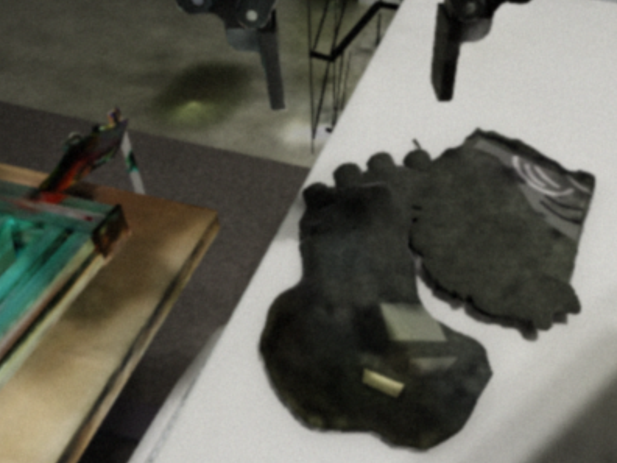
(1) how far apart the point at (260, 13) and the black glove at pixel (362, 303)
Answer in a sentence.
Solution: From the point at (260, 13) to the black glove at pixel (362, 303) it is 15.4 centimetres.
(2) Could you tell me how far apart the point at (349, 74) and the point at (435, 214) really are? Answer in a sentence.
Solution: The point at (435, 214) lies at a distance from the point at (349, 74) of about 190.9 centimetres.
(3) Camera-wise, the black glove at pixel (362, 303) or the point at (483, 137), which is closer? Answer in a sentence.
Solution: Comparing the black glove at pixel (362, 303) with the point at (483, 137), the nearer to the camera is the black glove at pixel (362, 303).
(4) Depth comparison between the point at (613, 219) and the point at (31, 145): which is farther? Answer in a sentence.
Solution: Comparing the point at (613, 219) with the point at (31, 145), the object at greater depth is the point at (31, 145).
